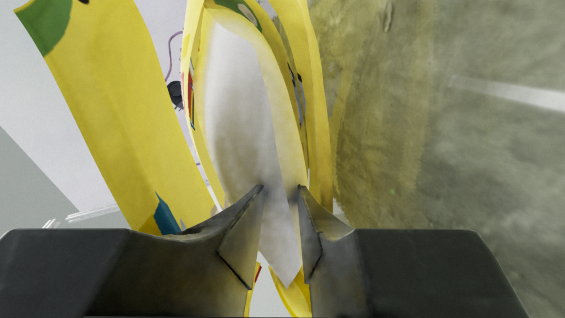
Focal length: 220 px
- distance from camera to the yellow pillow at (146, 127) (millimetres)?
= 108
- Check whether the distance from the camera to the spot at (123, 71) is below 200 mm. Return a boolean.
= True
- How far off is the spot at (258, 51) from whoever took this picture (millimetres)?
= 109
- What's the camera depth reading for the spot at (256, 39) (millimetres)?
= 121
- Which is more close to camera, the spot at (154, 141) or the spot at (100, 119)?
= spot at (100, 119)
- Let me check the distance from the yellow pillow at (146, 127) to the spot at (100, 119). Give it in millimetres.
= 43
